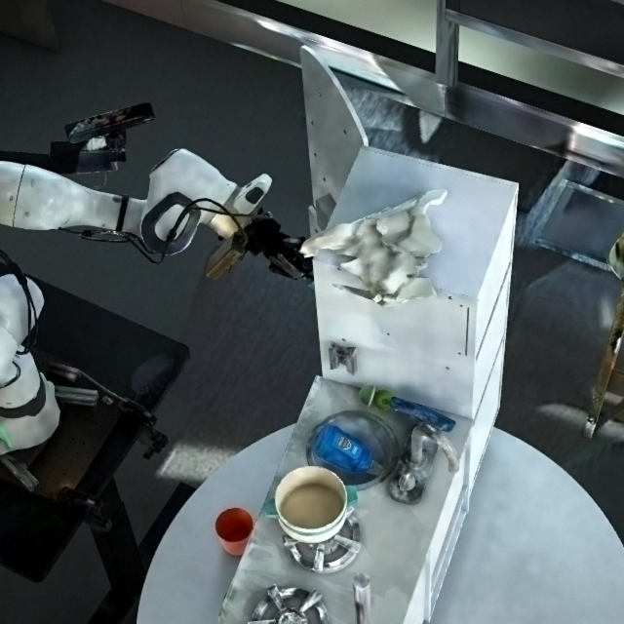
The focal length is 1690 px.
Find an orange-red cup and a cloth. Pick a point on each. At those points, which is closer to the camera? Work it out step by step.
Orange-red cup: pixel (237, 532), depth ≈ 344.4 cm
Cloth: pixel (382, 265), depth ≈ 274.3 cm
Depths: 274.3 < 344.4
Answer: cloth
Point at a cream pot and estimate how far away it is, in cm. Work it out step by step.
Pixel: (322, 500)
Edge pixels: (281, 479), (341, 526)
Size in the image = √((341 - 281)² + (526 - 479)²) = 76 px
Actual size ≈ 13.0 cm
Depth = focal length · actual size / size in the image = 1690 · 13.0 / 76 = 289.1 cm
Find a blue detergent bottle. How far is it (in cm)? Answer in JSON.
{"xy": [357, 457], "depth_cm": 301.4}
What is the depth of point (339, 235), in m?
2.776
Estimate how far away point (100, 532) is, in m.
3.765
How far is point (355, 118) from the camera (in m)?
2.921
